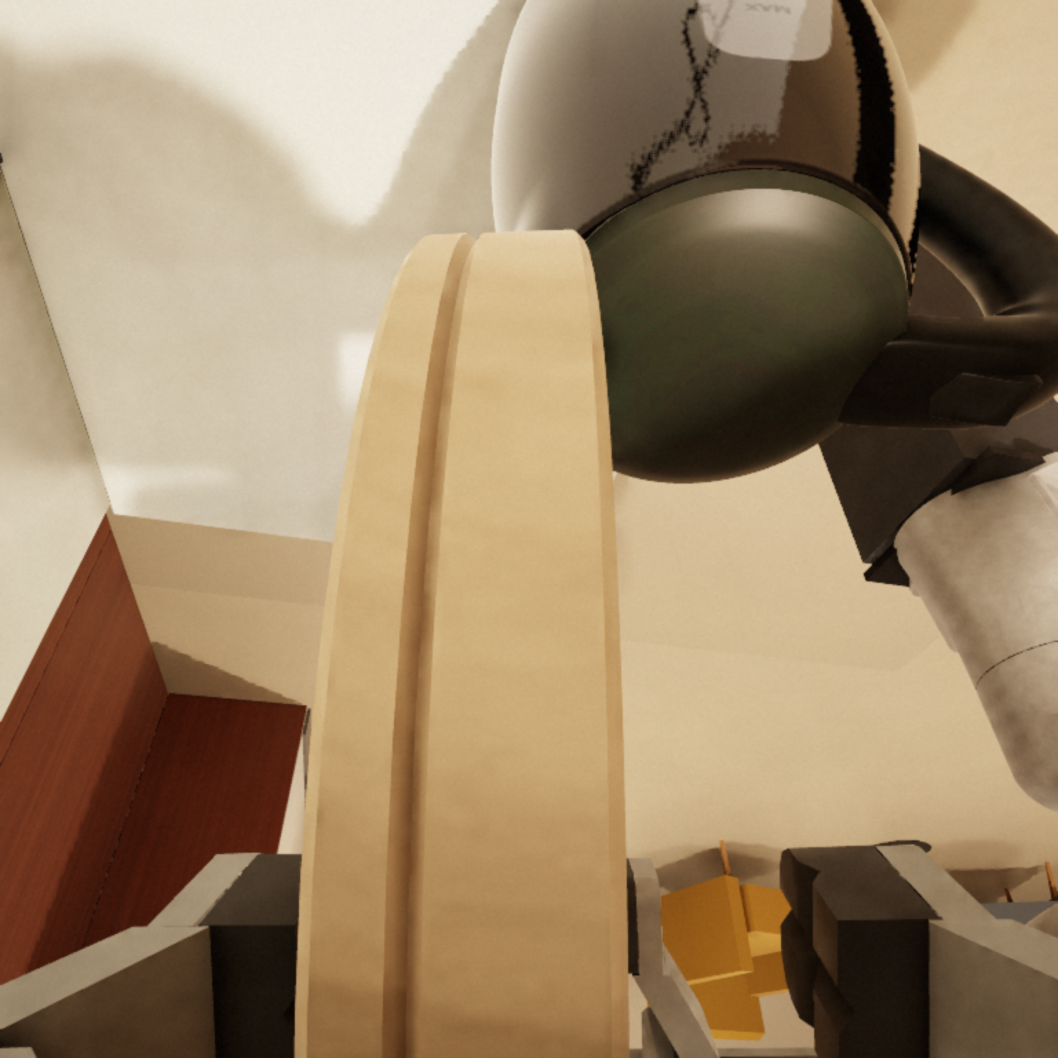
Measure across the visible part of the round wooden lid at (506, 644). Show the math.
True size ≈ 1.8 cm
Edges: (319, 644), (619, 644)
Apparent size = 619 − 319 = 300 px
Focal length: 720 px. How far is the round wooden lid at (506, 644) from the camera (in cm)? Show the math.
Depth = focal length × true size / apparent size = 720 × 1.8 / 300 = 4.3 cm
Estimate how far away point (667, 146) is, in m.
0.185
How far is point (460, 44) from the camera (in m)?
0.345
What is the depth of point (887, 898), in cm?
7.0
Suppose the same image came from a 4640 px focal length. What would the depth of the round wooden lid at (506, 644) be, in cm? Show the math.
Depth = focal length × true size / apparent size = 4640 × 1.8 / 300 = 27.8 cm
